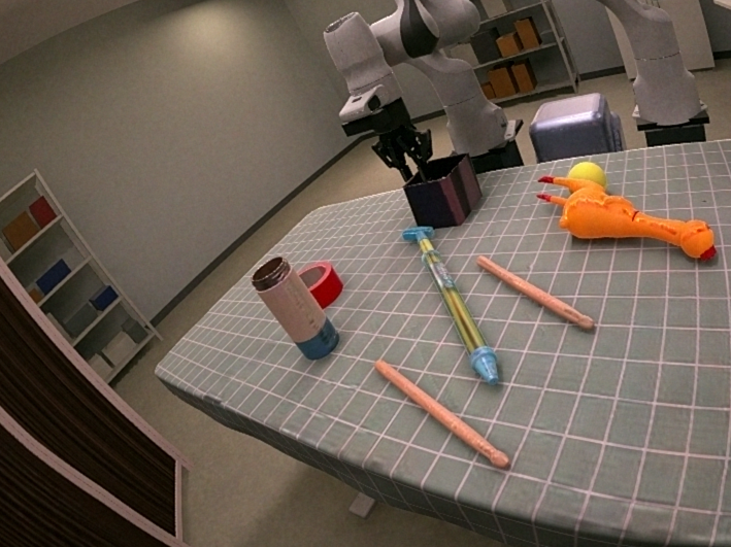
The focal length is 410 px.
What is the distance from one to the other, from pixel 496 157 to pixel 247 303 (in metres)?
0.69

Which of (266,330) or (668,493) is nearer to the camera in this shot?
(668,493)

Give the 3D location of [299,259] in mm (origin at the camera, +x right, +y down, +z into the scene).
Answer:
(-161, -35, 978)

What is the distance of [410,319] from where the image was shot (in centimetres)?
57.8

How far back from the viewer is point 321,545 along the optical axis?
1.06 metres

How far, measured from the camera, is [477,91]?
35.53 inches

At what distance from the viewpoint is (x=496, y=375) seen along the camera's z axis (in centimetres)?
39.8

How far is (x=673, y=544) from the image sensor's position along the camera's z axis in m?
0.19

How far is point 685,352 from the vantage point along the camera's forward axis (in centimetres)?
30.8

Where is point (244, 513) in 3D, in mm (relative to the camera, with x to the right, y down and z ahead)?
(-447, 899, 1287)

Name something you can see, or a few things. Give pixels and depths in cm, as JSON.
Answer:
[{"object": "orange rubber chicken", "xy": [617, 214], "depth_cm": 45.5}, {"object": "black box", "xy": [446, 203], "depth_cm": 71.5}]

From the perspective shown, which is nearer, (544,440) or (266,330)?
(544,440)

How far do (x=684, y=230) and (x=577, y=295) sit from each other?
0.16 metres

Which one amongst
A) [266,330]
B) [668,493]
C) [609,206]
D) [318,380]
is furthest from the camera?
[266,330]

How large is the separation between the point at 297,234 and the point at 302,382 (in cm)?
63.9

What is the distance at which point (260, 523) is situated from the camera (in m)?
1.22

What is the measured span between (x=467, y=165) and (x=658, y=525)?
0.66m

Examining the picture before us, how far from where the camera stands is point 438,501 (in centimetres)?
35.1
